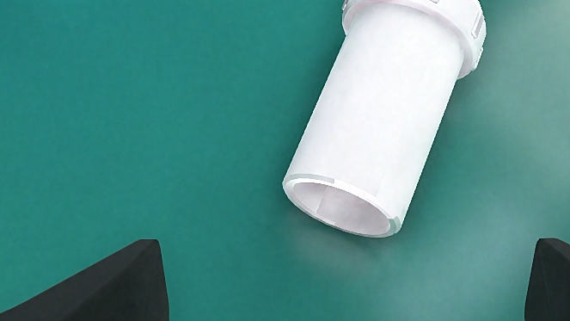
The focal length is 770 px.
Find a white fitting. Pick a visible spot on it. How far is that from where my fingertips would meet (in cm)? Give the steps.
Where the fingertips would meet: pixel (347, 275), depth ≈ 11.3 cm
White fitting: pixel (386, 144), depth ≈ 14.3 cm
Forward = object depth − fingertip depth = 14.3 − 11.3 = 3.0 cm
Right of the fingertips ≈ 0.8 cm
Down from the fingertips ≈ -2.3 cm
Distance = √(forward² + right² + down²) = √(3.0² + 0.8² + (-2.3)²) = 3.9 cm
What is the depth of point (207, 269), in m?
0.158
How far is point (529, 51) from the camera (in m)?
0.181
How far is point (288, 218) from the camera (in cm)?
16.3
